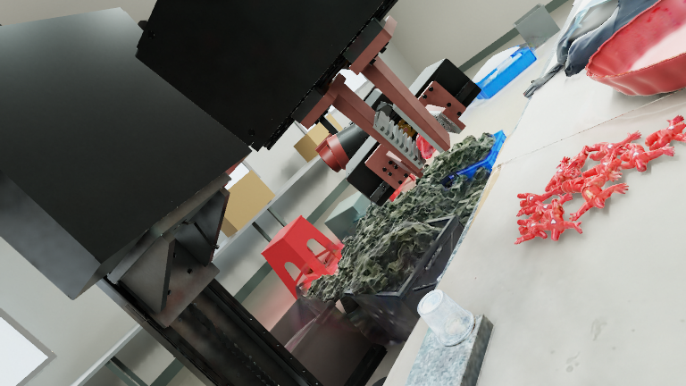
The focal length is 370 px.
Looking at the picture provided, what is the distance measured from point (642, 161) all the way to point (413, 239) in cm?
117.5

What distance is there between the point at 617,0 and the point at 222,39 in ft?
2.509

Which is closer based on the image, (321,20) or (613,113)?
(321,20)

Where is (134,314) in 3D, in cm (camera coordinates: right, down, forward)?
(-35.2, 20.6, 63.3)

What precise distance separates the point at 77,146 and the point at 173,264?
11.49 inches

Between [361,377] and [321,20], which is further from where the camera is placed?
[361,377]

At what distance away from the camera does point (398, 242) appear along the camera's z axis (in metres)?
1.499

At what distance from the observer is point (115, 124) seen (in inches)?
19.46

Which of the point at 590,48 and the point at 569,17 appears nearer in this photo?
the point at 590,48

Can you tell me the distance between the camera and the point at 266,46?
0.639 feet

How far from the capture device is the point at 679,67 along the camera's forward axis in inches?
14.50

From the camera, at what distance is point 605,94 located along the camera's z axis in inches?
20.75

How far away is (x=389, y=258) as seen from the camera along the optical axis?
154.7 centimetres

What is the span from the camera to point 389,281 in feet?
4.832

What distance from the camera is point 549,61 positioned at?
86.8 centimetres

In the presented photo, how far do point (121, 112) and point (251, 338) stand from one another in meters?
0.504

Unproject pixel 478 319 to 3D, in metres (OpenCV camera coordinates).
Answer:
(0.115, 0.108, 0.320)

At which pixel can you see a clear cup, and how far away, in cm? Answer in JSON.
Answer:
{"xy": [440, 308], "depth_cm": 31.0}
